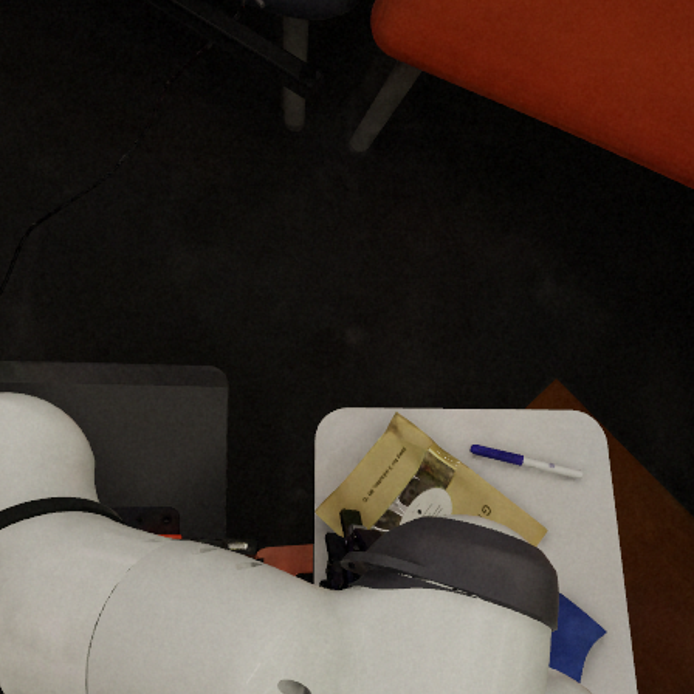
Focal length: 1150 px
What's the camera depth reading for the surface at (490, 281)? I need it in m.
About 2.18m.

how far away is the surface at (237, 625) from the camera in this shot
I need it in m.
About 0.56m.

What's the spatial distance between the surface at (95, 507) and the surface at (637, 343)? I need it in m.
About 1.65m.

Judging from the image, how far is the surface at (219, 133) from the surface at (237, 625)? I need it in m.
About 1.75m.

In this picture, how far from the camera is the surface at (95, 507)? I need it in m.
About 0.69m.

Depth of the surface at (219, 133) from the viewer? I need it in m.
About 2.21m.

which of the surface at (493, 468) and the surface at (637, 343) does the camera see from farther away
The surface at (637, 343).

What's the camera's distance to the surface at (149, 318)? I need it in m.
About 2.04m.

